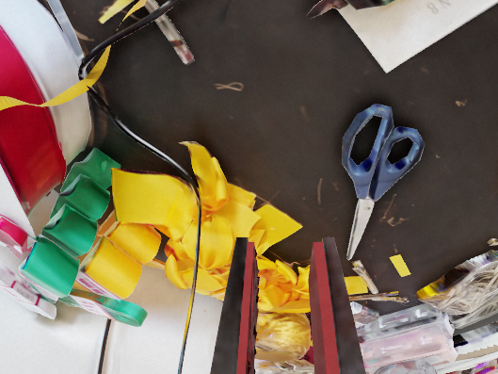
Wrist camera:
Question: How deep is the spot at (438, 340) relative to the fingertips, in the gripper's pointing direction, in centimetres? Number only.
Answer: 5.3

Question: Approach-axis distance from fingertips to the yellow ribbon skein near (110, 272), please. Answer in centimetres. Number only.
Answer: 4.5

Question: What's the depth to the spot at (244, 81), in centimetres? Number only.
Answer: 16.7

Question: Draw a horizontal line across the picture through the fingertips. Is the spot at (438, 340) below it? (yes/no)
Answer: yes

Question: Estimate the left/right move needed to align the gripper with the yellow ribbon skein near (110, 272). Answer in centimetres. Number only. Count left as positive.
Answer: 11.8

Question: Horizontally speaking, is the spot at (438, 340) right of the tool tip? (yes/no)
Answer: yes

